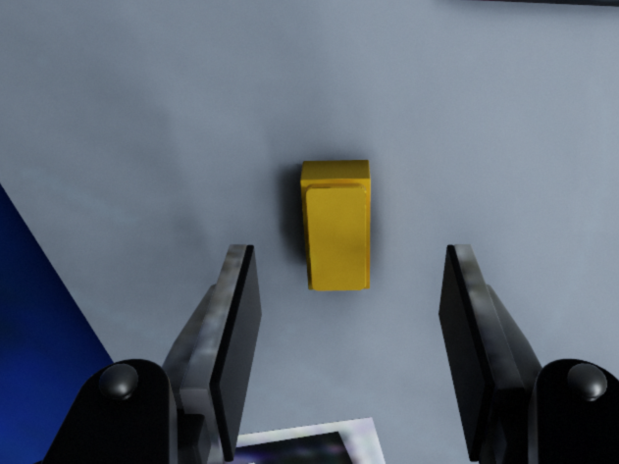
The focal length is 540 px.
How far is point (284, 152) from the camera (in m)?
0.126
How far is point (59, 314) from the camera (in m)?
0.162
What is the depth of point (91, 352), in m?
0.170
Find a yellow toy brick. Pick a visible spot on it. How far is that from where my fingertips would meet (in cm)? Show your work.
Where the fingertips would meet: at (350, 283), depth ≈ 11.6 cm
Yellow toy brick: at (330, 189), depth ≈ 11.9 cm
Forward = object depth − fingertip depth = 11.9 − 11.6 = 0.3 cm
Right of the fingertips ≈ -0.4 cm
Down from the fingertips ≈ -2.0 cm
Distance = √(forward² + right² + down²) = √(0.3² + (-0.4)² + (-2.0)²) = 2.1 cm
